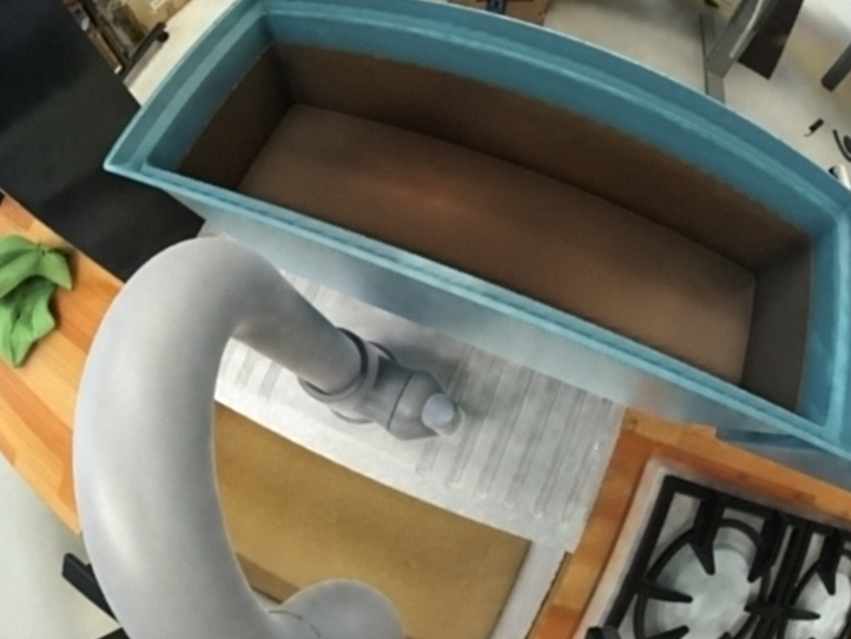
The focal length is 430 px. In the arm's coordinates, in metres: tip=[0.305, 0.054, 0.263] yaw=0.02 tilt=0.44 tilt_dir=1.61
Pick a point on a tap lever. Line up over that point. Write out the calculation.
Tap lever: at (409, 420)
Spot straight below the gripper: (432, 503)
Gap right in the picture ≈ -0.008 m
Gap up in the picture ≈ 0.063 m
Picture right, in the arm's axes = (cos(yaw), sin(yaw)) = (cos(0.02), sin(0.02)) = (1.000, 0.020)
Picture up, in the arm's axes = (-sin(yaw), cos(yaw)) = (-0.020, 1.000)
Move = gap right × picture right + gap up × picture up = -0.008 × (1.000, 0.020) + 0.063 × (-0.020, 1.000) = (-0.009, 0.063) m
Target = tip + move = (0.305, 0.054) + (-0.009, 0.063) = (0.296, 0.117) m
Distance to move = √((-0.009)² + 0.063²) = 0.064 m
Lined up to begin with (within 0.02 m)? 0.064 ≥ 0.02, so no
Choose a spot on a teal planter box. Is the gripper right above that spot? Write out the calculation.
Teal planter box: at (370, 178)
Spot straight below the gripper: (432, 503)
Gap right in the picture ≈ -0.022 m
Gap up in the picture ≈ 0.159 m
Picture right, in the arm's axes = (cos(yaw), sin(yaw)) = (cos(0.02), sin(0.02)) = (1.000, 0.020)
Picture up, in the arm's axes = (-sin(yaw), cos(yaw)) = (-0.020, 1.000)
Move = gap right × picture right + gap up × picture up = -0.022 × (1.000, 0.020) + 0.159 × (-0.020, 1.000) = (-0.025, 0.159) m
Target = tip + move = (0.305, 0.054) + (-0.025, 0.159) = (0.280, 0.213) m
Distance to move = √((-0.025)² + 0.159²) = 0.161 m
Lined up (within 0.02 m)? 0.161 ≥ 0.02, so no
